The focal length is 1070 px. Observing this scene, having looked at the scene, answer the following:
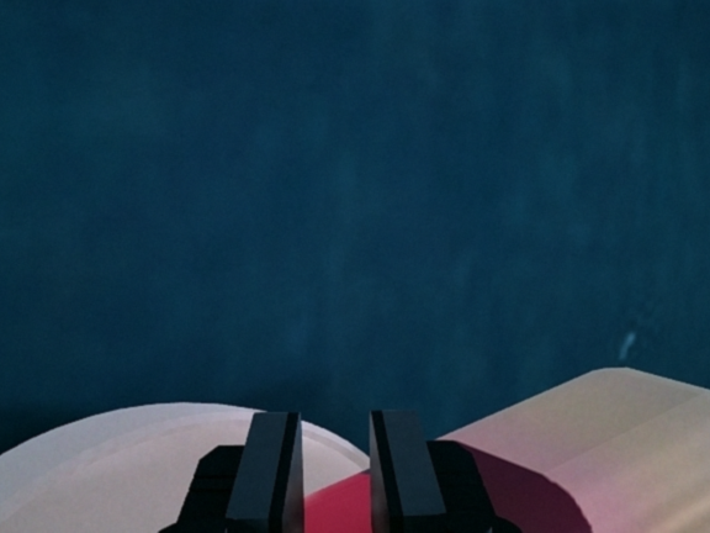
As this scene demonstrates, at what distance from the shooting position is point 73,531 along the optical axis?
0.204 metres

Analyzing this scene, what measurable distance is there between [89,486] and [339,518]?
6.0cm

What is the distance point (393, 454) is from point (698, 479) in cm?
7.3

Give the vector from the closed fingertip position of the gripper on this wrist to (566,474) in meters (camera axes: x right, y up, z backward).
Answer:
(0.037, -0.001, -0.022)

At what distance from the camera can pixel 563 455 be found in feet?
0.592

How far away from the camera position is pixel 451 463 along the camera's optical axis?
0.146 metres

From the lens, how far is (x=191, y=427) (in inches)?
6.67

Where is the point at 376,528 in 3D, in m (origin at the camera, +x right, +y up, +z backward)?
(0.003, -0.036, -0.148)

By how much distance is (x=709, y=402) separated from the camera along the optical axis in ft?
0.652

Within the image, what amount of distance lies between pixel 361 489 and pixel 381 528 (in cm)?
3.7

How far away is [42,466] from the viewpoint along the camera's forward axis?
0.157 metres

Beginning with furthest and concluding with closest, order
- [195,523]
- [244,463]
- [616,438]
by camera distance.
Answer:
1. [616,438]
2. [244,463]
3. [195,523]

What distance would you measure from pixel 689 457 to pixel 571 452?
2.2cm

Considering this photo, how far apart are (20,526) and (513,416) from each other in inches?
3.66

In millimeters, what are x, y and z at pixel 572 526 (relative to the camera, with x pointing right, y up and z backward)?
(34, -40, -167)

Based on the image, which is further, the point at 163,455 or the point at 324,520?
the point at 163,455

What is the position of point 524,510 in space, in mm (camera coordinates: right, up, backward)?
(26, -38, -166)

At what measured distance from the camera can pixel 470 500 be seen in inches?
5.30

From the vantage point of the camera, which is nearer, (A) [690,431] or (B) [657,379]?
(A) [690,431]

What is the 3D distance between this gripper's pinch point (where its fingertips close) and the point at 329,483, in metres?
0.059

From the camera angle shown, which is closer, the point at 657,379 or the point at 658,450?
the point at 658,450

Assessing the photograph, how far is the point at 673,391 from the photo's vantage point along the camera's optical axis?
20.3 centimetres

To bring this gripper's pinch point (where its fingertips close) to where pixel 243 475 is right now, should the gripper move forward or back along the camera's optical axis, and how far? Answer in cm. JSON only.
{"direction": "back", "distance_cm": 2.0}

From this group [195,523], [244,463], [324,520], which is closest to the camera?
[195,523]

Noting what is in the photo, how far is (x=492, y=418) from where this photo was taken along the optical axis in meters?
0.199

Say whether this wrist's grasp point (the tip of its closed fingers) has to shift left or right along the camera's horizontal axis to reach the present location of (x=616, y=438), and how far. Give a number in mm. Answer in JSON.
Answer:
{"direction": "right", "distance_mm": 48}
